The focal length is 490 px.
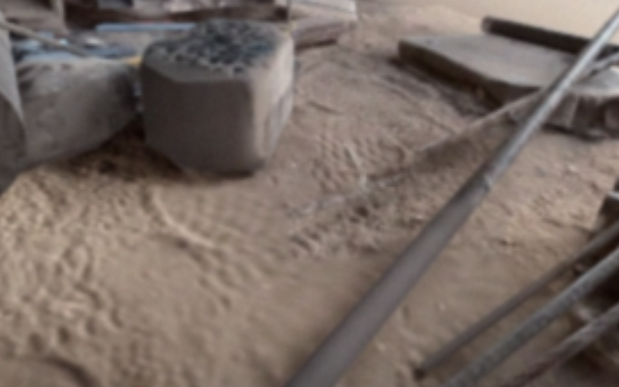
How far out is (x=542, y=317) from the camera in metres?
0.332

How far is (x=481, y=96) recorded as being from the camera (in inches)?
28.69

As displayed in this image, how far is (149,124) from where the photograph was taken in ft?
1.662

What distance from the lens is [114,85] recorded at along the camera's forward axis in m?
0.503

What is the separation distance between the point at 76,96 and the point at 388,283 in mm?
336

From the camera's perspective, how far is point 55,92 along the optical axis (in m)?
0.451

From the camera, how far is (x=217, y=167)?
50.5 cm

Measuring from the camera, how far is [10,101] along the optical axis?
306mm

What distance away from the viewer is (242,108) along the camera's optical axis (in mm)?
475

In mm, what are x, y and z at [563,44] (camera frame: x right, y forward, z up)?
(460, 831, 274)

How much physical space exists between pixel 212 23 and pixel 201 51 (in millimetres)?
101

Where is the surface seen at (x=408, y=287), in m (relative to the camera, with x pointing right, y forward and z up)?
(0.070, 0.353, -0.061)
